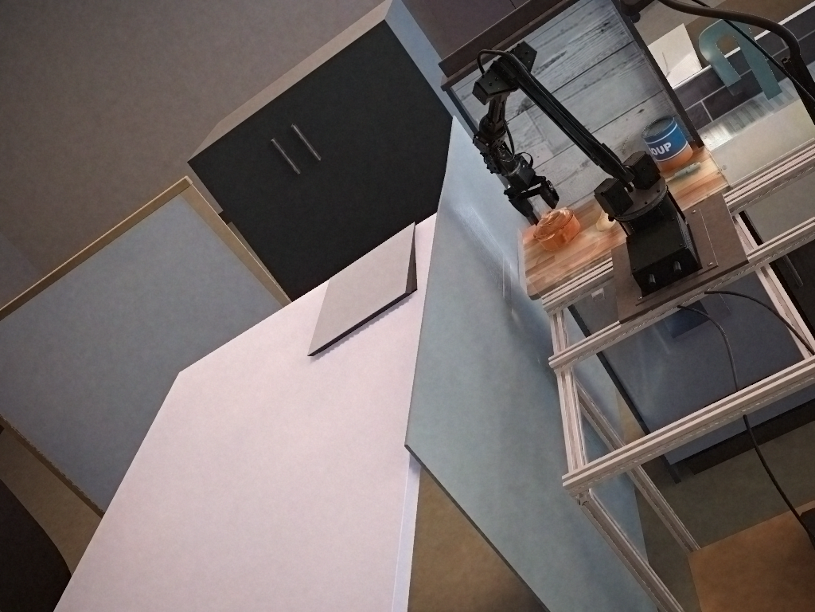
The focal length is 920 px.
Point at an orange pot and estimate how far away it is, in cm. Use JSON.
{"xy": [563, 233], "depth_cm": 173.5}
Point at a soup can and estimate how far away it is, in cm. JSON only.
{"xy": [676, 151], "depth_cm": 169.9}
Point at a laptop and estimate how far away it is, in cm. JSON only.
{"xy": [376, 290], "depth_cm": 164.7}
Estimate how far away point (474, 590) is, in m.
2.004
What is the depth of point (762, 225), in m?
1.569
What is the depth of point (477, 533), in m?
2.153
